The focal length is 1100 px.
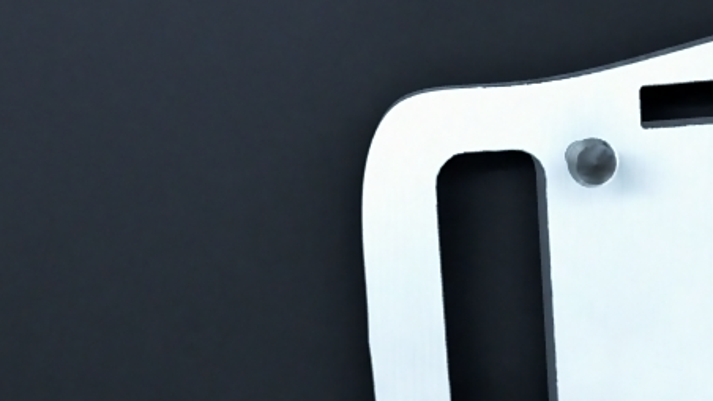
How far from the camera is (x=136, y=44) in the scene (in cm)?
30.3

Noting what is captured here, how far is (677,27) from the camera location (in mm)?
295

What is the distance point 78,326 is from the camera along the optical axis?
0.314 m

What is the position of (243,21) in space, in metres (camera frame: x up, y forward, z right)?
(0.048, 0.301, -0.030)

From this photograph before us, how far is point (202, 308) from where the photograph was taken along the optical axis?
12.26 inches

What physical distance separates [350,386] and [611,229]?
0.087 metres

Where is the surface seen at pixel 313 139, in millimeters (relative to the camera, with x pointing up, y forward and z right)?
(17, 304, -12)

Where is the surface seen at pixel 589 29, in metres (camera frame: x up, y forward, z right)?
(0.046, 0.296, 0.063)

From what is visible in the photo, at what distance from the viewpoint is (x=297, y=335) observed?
12.26 inches

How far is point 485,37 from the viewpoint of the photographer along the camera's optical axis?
0.298m

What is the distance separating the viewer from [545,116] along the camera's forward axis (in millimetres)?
279

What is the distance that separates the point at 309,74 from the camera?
30.2 centimetres

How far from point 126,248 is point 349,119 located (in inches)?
2.84

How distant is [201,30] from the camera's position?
0.989 feet
